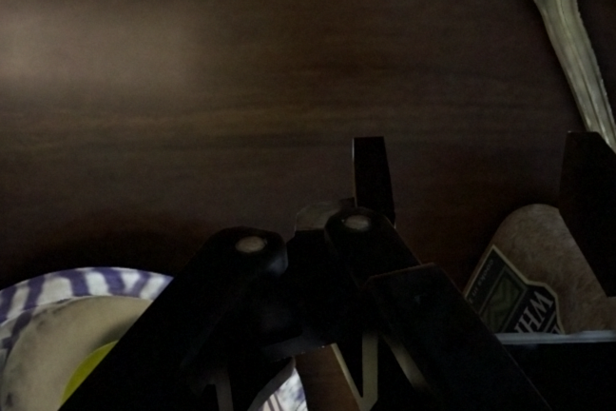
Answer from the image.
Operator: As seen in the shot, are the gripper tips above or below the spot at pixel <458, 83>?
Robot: In the shot, the gripper tips are below the spot at pixel <458, 83>.
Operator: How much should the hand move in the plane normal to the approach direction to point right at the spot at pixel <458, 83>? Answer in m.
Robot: Move the gripper 0.02 metres right and 0.02 metres down.
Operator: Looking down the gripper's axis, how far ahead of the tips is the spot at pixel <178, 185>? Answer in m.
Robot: Roughly 0.11 metres.
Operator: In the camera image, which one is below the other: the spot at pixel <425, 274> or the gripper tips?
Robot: The spot at pixel <425, 274> appears below the gripper tips in the camera image.
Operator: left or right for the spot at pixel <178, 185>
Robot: Left.
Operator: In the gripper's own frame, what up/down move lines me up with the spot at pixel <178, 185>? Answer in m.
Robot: Go 0.06 metres down.
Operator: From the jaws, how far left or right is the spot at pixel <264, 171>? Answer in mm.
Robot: 61 millimetres left, approximately.
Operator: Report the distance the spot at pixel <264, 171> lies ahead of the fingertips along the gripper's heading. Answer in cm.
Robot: 11 centimetres from the fingertips.
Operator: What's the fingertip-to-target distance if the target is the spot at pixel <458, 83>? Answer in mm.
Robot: approx 127 millimetres
